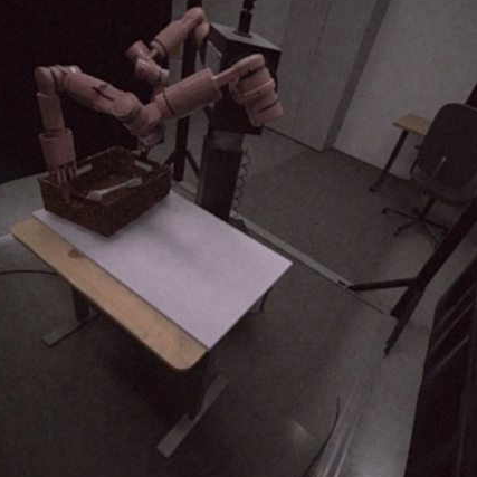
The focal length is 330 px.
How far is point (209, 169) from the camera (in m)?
1.308
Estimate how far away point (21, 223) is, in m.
1.109
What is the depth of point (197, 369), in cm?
111.5
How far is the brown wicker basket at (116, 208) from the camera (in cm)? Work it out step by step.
Physical size ≈ 43.8 cm
Edge pixels: (55, 215), (172, 168)
Size in pixels = √((172 − 55)² + (215 − 168)²) = 126 px
Depth = focal length × physical size ÷ size in pixels = 330 × 43.8 ÷ 126 = 114.7 cm
